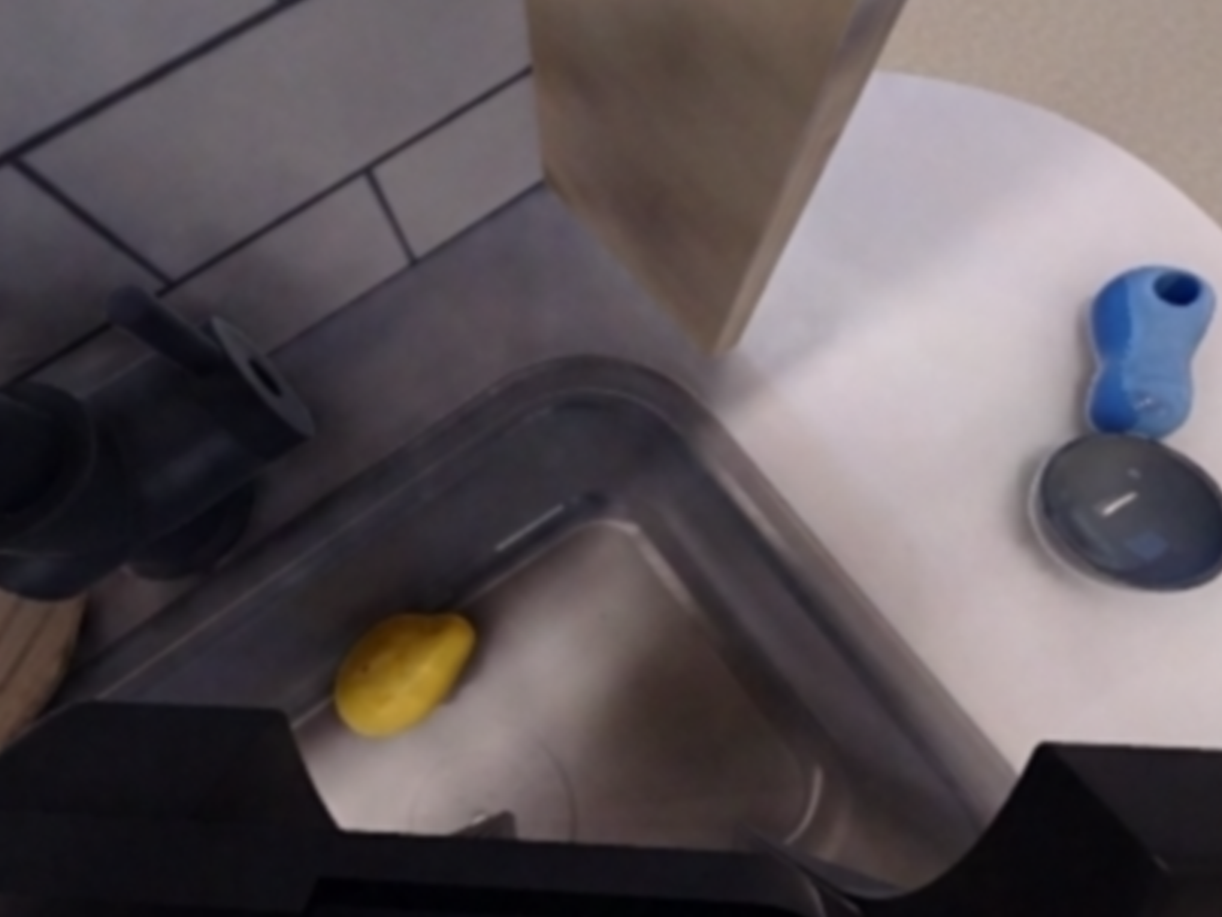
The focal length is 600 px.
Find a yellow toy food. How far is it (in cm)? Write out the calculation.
Position in the image: (403, 691)
Edges: (367, 632), (438, 703)
Size in pixels = √((438 - 367)² + (703 - 632)²) = 100 px
Actual size ≈ 2.9 cm
Distance = focal length × actual size / size in pixels = 600 × 2.9 / 100 = 17.4 cm
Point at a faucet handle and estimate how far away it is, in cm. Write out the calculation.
Position in the image: (246, 388)
Edges: (129, 284), (301, 444)
Size in pixels = √((301 - 129)² + (444 - 284)²) = 235 px
Actual size ≈ 4.4 cm
Distance = focal length × actual size / size in pixels = 600 × 4.4 / 235 = 11.2 cm
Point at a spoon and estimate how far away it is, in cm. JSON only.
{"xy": [1078, 503], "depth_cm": 14.5}
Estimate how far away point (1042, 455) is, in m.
0.15
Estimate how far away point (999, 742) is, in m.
0.13
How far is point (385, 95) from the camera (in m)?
0.12
